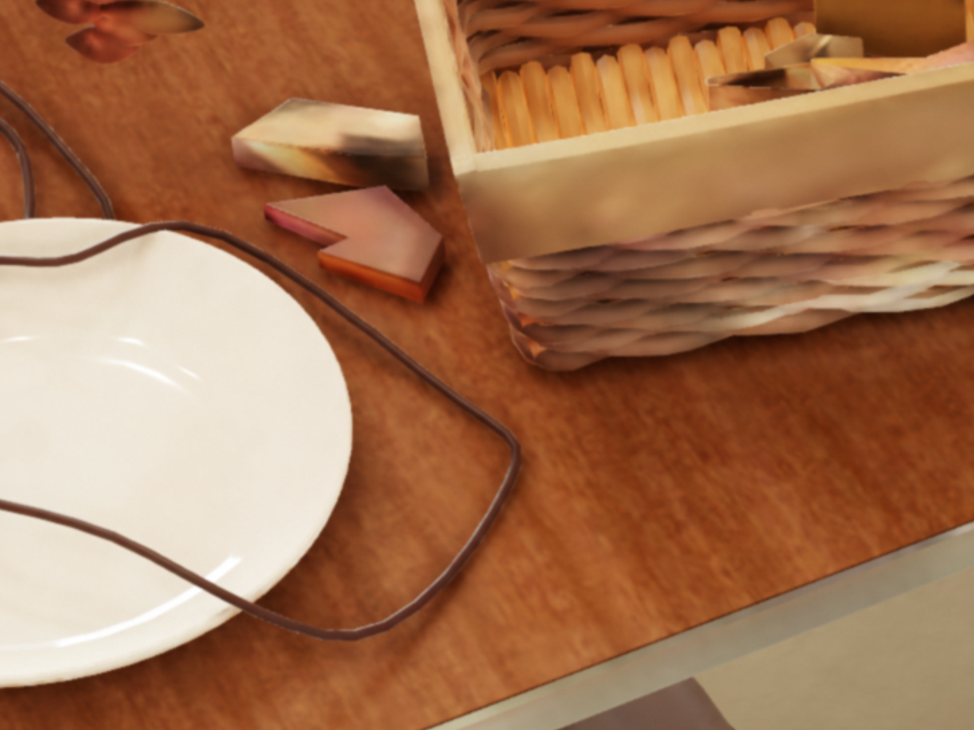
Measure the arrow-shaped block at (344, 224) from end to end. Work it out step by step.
Physical size ≈ 6.6 cm
Endpoints: (279, 202), (444, 259)
Size in the image = √((444 - 279)² + (259 - 202)²) = 175 px
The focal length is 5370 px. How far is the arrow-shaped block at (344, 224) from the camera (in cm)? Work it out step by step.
Depth = focal length × physical size / size in the image = 5370 × 6.6 / 175 = 202.5 cm
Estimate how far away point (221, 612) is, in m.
1.765
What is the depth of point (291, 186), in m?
1.945
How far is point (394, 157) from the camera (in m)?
1.926
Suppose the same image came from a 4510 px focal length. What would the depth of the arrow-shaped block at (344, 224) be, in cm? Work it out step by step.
Depth = focal length × physical size / size in the image = 4510 × 6.6 / 175 = 170.1 cm
